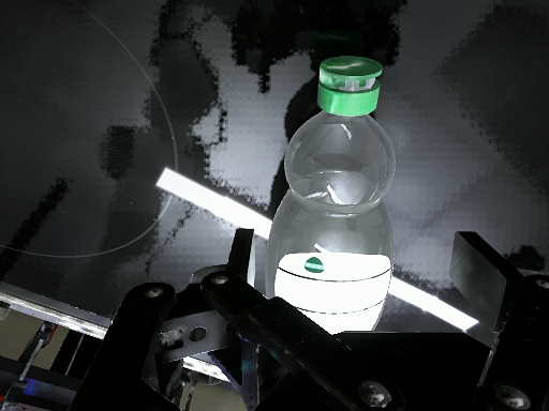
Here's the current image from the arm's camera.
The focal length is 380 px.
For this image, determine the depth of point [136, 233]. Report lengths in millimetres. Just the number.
289
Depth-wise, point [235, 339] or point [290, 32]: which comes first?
point [235, 339]
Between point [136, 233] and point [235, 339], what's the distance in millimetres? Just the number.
195
